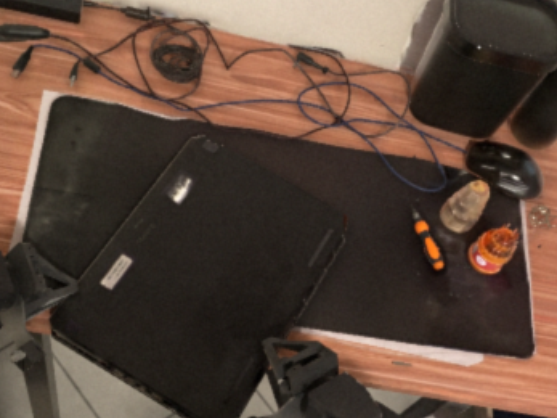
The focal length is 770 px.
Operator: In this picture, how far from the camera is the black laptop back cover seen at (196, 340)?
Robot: about 95.5 cm
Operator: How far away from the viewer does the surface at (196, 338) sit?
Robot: about 95.6 cm
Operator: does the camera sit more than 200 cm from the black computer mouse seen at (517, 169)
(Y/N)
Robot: N
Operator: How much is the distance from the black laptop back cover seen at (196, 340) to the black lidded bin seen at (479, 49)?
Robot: about 55.2 cm
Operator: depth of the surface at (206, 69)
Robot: about 122.2 cm
